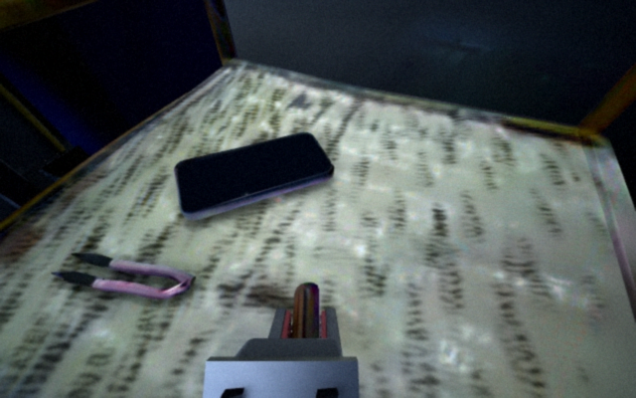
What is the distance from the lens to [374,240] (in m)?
0.208

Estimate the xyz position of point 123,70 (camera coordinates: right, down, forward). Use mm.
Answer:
(-306, -203, 397)

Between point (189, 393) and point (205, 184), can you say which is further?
point (205, 184)

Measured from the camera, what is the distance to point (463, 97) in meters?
1.309

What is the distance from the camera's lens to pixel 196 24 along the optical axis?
488 millimetres

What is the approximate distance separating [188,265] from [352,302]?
0.129 meters

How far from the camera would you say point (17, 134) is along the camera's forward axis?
3.114 feet

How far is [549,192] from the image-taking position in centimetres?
23.7

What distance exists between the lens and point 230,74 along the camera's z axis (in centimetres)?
37.0

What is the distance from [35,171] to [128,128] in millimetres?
988

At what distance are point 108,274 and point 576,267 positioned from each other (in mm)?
357

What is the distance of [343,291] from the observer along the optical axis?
0.184 meters

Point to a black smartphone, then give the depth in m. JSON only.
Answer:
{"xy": [264, 174], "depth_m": 0.235}

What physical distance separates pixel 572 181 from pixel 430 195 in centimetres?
14.4

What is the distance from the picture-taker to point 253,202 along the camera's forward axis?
0.233 meters

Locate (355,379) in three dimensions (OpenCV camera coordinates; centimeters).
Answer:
(0.7, 3.2, 4.4)

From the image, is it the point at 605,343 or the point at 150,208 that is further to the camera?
the point at 150,208

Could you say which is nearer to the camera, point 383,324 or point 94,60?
point 383,324
